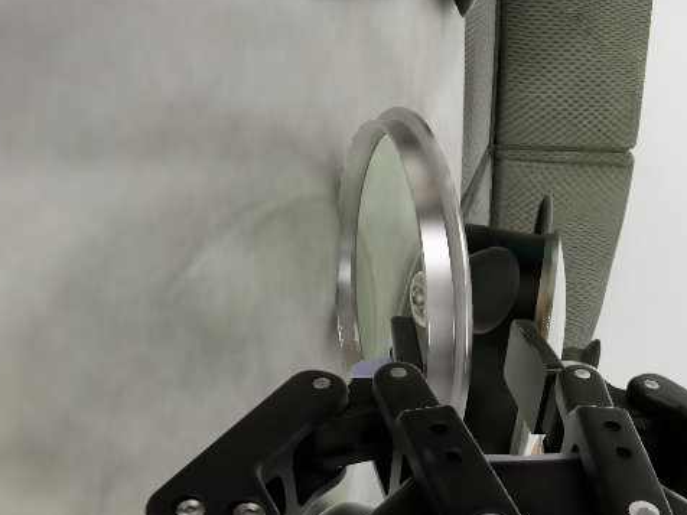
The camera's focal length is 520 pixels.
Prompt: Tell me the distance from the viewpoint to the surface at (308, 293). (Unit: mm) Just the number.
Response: 244

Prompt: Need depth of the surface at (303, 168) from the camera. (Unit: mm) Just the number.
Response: 223

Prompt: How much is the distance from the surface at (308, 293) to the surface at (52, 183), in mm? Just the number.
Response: 150

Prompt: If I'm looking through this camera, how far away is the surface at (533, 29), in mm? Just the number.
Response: 993

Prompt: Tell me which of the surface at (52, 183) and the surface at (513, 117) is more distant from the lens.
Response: surface at (513, 117)

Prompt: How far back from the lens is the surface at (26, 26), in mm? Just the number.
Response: 91

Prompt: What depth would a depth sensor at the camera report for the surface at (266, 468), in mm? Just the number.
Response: 92

